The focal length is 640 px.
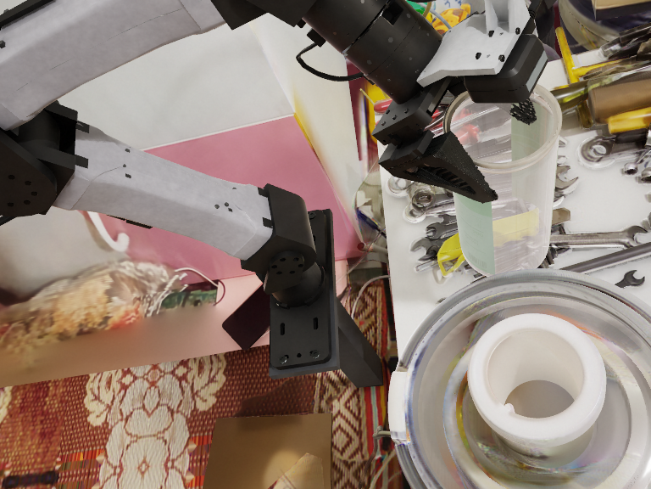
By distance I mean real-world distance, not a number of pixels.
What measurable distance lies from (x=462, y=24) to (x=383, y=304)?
0.697m

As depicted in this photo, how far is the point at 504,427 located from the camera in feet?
1.163

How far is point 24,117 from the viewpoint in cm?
44.7

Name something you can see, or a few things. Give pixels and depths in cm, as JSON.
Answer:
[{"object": "open end wrench", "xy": [444, 228], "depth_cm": 75.3}, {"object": "metal wrench", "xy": [603, 238], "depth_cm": 68.3}, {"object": "white hollow cylinder", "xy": [523, 339], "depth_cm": 38.7}, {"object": "flattened carton", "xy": [240, 454], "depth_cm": 101.7}]

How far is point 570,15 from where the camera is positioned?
3.008 feet

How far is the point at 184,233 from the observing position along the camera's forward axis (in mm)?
599

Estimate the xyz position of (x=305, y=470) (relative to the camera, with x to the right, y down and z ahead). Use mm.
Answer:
(-30, 343, 970)

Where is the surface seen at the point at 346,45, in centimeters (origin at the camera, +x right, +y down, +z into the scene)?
(1.5, -13.9, 44.6)

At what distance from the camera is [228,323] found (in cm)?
113.7

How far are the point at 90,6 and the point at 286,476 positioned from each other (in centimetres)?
77.0

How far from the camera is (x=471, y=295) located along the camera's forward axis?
1.523ft

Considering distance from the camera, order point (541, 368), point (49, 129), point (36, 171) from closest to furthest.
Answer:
1. point (541, 368)
2. point (36, 171)
3. point (49, 129)

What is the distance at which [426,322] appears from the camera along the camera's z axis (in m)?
0.468

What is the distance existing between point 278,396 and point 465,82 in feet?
2.464

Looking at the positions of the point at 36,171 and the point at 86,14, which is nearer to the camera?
the point at 86,14

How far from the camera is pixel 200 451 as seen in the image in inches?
41.17

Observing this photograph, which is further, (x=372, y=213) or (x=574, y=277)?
(x=372, y=213)

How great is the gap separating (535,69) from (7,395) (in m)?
1.193
